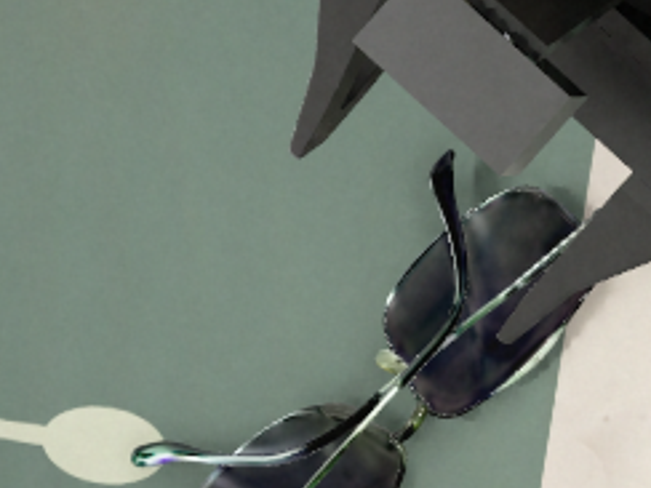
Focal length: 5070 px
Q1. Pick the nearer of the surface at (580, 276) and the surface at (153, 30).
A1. The surface at (580, 276).

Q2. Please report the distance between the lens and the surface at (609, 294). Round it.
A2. Approx. 131 centimeters.

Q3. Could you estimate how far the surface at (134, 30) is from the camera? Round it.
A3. Approx. 132 centimeters.

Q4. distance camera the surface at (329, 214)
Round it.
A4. Approx. 131 centimeters.

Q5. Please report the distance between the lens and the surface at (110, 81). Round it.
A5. Approx. 132 centimeters.

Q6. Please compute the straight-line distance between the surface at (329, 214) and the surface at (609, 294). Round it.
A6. Approx. 8 centimeters.

